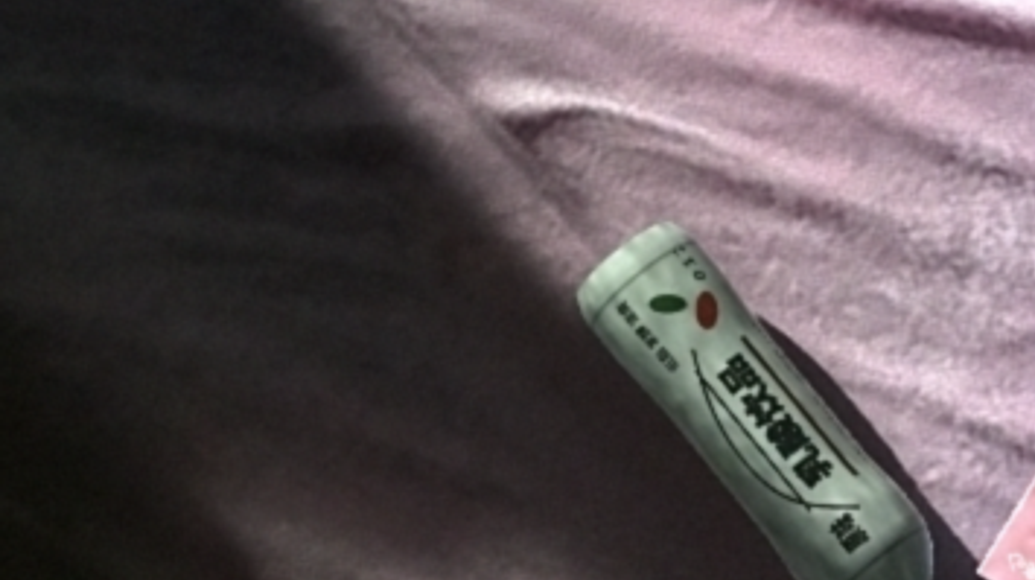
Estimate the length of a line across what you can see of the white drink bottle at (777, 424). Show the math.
True size ≈ 5.6 cm
Opposite edges: (717, 474), (815, 394)
Apparent size = √((815 - 717)² + (474 - 394)²) = 127 px
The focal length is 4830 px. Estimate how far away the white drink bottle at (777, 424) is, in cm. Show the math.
Distance = focal length · true size / apparent size = 4830 · 5.6 / 127 = 213.0 cm
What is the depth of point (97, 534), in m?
2.184
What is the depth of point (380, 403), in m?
2.186
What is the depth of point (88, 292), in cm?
220.1
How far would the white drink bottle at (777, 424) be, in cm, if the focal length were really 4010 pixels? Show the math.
Distance = focal length · true size / apparent size = 4010 · 5.6 / 127 = 176.8 cm
